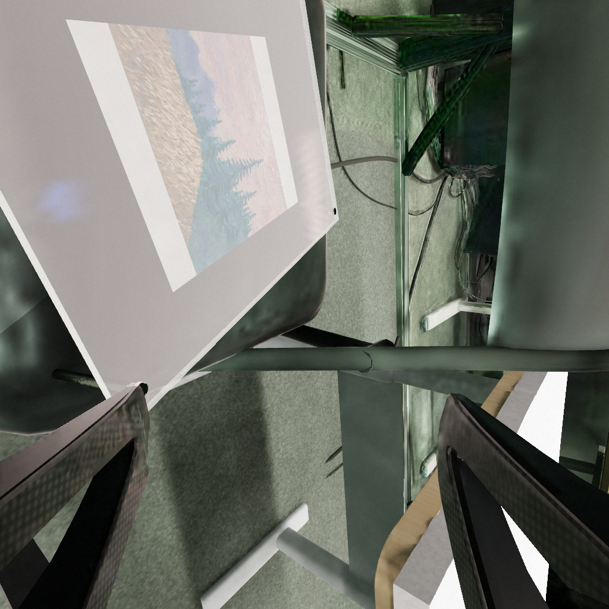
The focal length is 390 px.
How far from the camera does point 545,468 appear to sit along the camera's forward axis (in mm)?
65

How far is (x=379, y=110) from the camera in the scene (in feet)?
4.20

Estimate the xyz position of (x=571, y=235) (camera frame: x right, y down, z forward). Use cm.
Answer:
(21.8, -5.7, 32.1)

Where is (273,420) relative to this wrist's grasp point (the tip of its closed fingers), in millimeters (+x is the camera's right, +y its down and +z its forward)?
(-78, 282, 944)

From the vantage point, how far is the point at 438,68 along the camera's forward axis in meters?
1.51

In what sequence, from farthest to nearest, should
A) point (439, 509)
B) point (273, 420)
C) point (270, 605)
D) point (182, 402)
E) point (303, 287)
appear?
point (270, 605) → point (273, 420) → point (182, 402) → point (303, 287) → point (439, 509)

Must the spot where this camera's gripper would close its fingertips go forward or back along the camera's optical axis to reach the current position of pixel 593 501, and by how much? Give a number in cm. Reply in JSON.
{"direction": "back", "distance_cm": 4.1}

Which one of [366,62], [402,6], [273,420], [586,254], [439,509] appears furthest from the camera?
[402,6]

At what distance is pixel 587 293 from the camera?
32.4 cm

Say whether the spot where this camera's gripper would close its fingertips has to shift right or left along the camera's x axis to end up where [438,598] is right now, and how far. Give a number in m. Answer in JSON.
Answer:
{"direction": "right", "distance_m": 0.074}

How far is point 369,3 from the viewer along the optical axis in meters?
1.18

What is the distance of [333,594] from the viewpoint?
137.5cm

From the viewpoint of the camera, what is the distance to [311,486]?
47.54 inches

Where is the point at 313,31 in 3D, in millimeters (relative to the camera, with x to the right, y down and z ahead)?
(9, -270, 388)

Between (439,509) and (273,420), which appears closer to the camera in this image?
(439,509)

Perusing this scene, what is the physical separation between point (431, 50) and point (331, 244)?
697 mm

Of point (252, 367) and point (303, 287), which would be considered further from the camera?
point (303, 287)

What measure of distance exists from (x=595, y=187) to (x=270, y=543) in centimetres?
108.3

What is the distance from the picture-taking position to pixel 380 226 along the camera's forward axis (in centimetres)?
136.5

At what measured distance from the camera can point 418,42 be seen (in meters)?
1.25

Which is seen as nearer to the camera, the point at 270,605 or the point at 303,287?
the point at 303,287

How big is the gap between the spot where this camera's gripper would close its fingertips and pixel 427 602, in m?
0.17

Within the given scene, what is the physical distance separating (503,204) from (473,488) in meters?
0.31

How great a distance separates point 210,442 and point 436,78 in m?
1.52

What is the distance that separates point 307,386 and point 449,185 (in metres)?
1.21

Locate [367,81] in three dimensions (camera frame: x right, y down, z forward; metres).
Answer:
(0.194, -0.689, 1.210)
